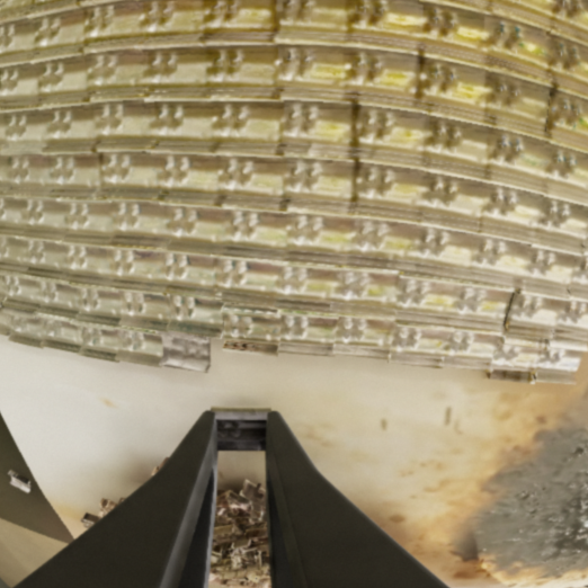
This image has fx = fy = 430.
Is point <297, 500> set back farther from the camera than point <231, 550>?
Nope
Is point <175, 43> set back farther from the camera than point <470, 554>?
Nope
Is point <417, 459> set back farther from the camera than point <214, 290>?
Yep
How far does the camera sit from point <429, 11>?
Approximately 3.0 inches
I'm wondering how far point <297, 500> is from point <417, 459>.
Approximately 3.4 inches
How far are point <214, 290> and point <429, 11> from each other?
Approximately 3.4 inches
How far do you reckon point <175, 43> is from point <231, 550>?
Approximately 7.4 inches
